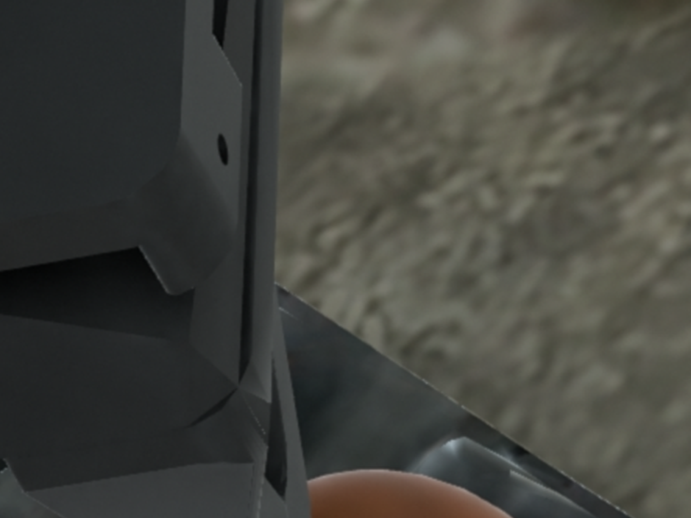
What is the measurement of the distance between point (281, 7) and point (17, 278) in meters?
0.042

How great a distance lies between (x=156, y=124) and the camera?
0.409m

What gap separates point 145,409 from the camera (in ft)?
1.399

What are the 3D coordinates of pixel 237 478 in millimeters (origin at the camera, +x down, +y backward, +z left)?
(17, -438, 8)

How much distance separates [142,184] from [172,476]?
0.120 ft

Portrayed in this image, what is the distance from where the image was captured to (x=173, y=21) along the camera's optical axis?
0.414 meters

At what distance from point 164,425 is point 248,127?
0.091 feet

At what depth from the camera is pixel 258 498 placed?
449mm

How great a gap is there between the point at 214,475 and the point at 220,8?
0.037m

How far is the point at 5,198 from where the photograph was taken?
409 mm

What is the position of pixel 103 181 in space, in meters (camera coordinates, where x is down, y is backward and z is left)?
(-0.006, -0.407, 0.018)

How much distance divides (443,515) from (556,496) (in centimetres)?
4.6

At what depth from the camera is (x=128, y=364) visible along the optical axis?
0.423 metres

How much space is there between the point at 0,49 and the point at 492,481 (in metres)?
0.166

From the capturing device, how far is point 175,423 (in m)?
0.427

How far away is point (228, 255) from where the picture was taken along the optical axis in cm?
43.1

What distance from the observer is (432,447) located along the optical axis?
1.938 feet

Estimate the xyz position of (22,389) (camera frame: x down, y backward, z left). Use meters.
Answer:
(0.010, -0.427, 0.025)
